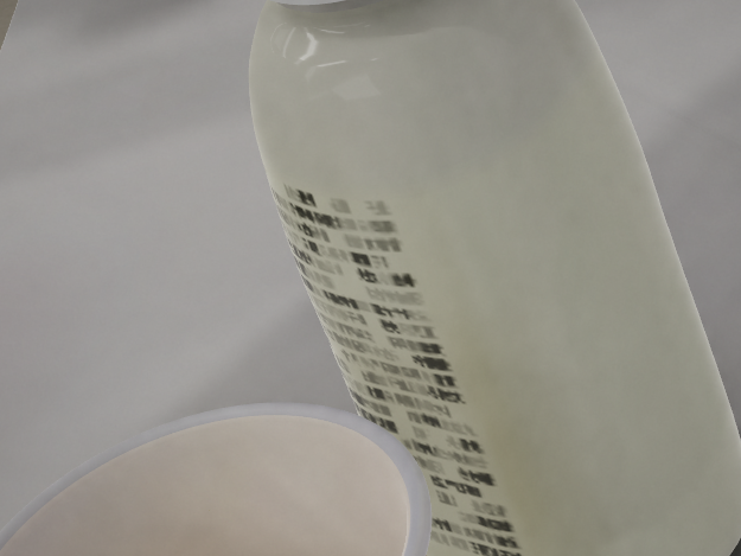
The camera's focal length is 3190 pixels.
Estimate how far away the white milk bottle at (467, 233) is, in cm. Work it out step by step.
Real span ≈ 5.7 cm
Endpoints: (306, 289), (649, 171)
Span in the image = √((649 - 306)² + (289 - 171)²) = 363 px
Depth = focal length × real span / span in the image = 3190 × 5.7 / 363 = 50.1 cm
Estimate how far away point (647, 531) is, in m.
0.519
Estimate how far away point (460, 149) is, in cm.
47.5
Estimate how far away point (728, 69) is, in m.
0.671
